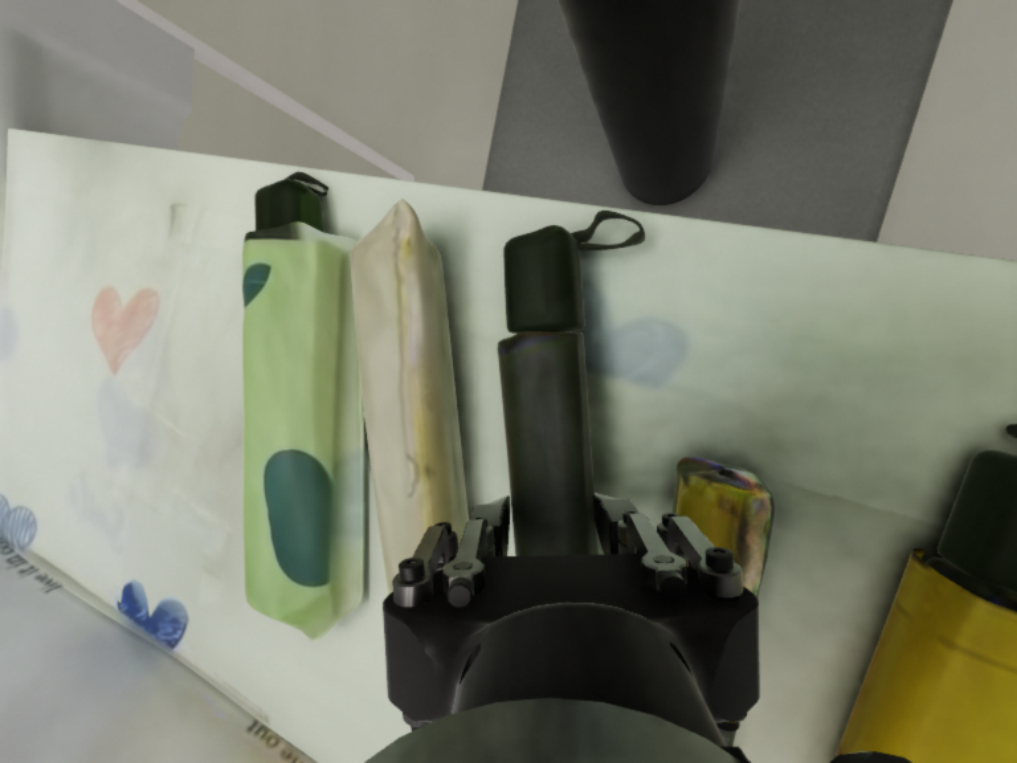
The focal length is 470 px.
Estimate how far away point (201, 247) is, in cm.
34.0
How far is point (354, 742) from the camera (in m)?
0.322
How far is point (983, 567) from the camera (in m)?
0.169
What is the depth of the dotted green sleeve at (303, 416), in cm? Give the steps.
Actual size ≈ 24.0 cm
Edges: (303, 222), (303, 633)
Apparent size = 633 - 222 = 411 px
Distance from the camera = focal length · actual size / apparent size = 470 · 24.0 / 411 = 27.4 cm
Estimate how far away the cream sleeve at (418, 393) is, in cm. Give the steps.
Actual size ≈ 4.9 cm
Edges: (362, 400), (455, 390)
Apparent size = √((455 - 362)² + (400 - 390)²) = 94 px
Distance from the camera = focal length · actual size / apparent size = 470 · 4.9 / 94 = 24.5 cm
